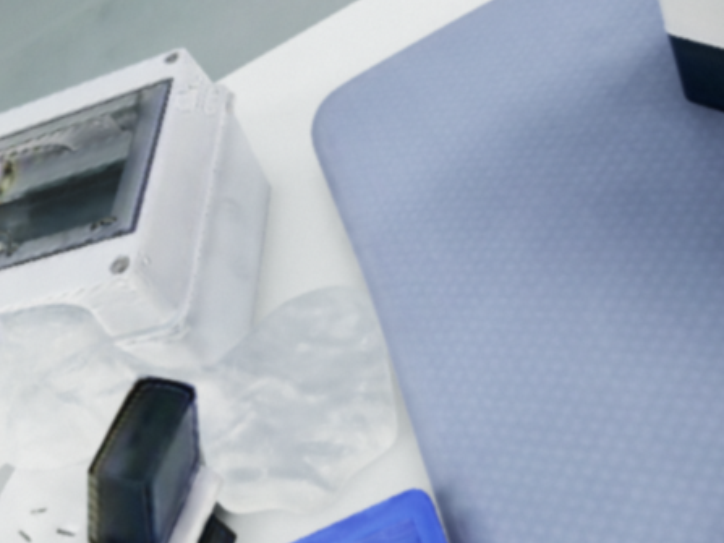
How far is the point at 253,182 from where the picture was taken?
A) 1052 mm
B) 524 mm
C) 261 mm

B) 524 mm

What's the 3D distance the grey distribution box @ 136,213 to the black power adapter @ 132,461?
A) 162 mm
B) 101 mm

B) 101 mm

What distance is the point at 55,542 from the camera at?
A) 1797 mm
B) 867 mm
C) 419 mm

C) 419 mm

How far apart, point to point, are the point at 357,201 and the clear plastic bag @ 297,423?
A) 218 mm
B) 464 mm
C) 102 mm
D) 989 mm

C) 102 mm

